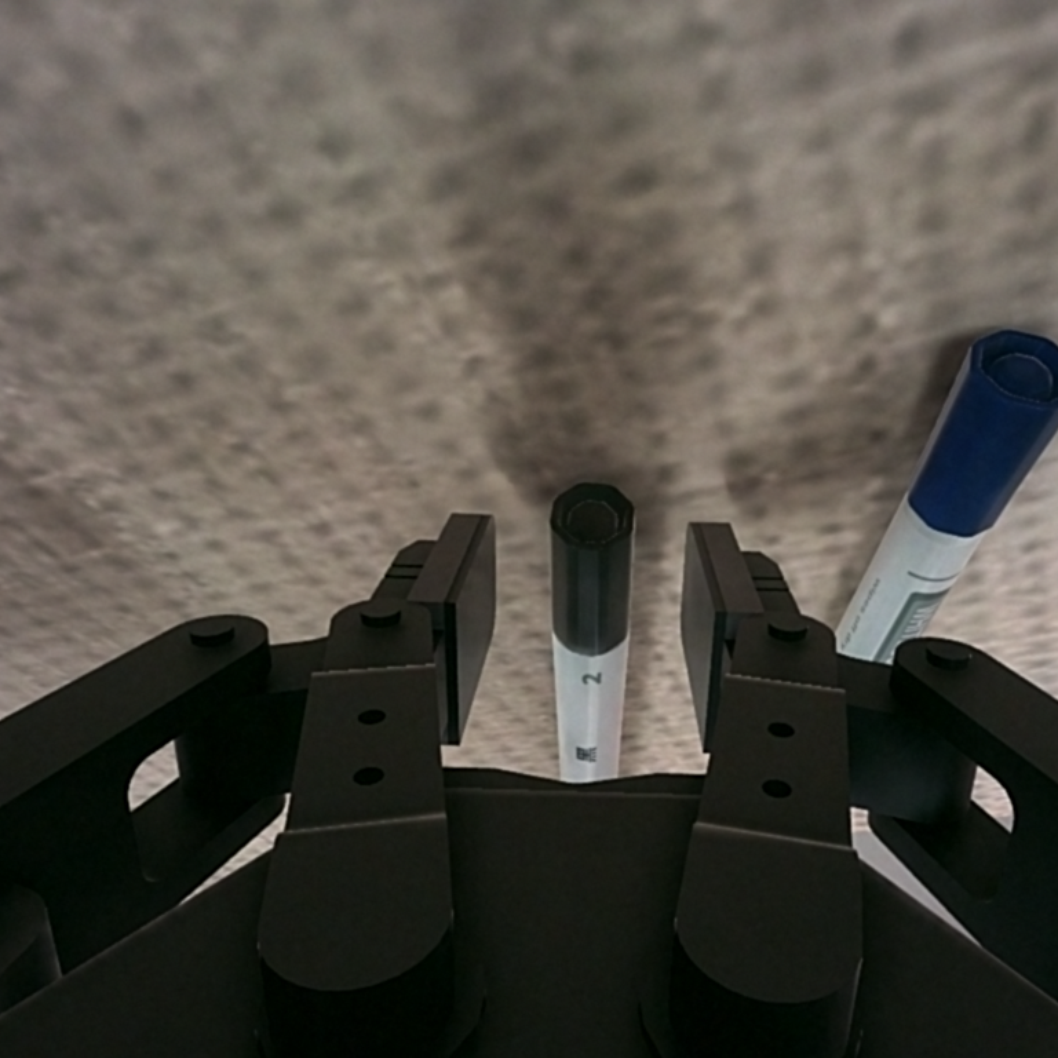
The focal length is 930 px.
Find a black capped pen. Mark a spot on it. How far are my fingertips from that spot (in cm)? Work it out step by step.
Where the fingertips would meet: at (589, 585), depth ~ 15.5 cm
Black capped pen: at (579, 722), depth ~ 20.7 cm
Ahead = object depth - fingertip depth = 20.7 - 15.5 = 5.2 cm
Right of the fingertips ~ -0.4 cm
Down from the fingertips ~ 3.4 cm
Distance = sqrt(ahead**2 + right**2 + down**2) = sqrt(5.2**2 + (-0.4)**2 + 3.4**2) = 6.2 cm
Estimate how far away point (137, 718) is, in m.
0.092
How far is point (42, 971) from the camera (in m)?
0.077
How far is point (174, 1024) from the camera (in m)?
0.061
